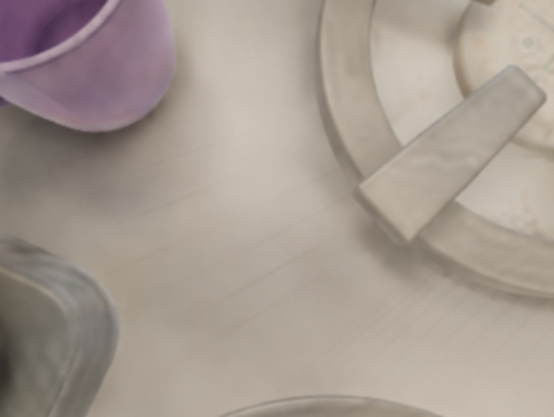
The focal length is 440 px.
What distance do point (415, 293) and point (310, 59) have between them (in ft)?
0.235

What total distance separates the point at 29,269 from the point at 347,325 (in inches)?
3.18

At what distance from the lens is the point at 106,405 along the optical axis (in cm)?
11.5

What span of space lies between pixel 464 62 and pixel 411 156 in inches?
1.54

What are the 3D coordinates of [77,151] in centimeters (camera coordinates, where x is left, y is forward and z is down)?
(5.5, 12.5, -1.6)

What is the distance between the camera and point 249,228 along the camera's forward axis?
0.396ft

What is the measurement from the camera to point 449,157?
97 millimetres

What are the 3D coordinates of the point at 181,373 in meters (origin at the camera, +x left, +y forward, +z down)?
(0.025, 0.115, 0.043)

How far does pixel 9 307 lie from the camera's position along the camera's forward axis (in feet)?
0.340

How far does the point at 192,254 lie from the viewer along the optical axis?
0.120 metres

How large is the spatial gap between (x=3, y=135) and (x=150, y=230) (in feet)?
0.164

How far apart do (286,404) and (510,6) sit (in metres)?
0.119

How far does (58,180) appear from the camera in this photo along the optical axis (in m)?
0.124

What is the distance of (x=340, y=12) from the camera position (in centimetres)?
11.8

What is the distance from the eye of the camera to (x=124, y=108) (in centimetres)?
11.0

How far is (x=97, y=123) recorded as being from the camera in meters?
0.112

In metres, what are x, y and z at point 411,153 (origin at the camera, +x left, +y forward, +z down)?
(-0.030, 0.098, -0.012)

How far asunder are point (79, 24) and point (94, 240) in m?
0.062
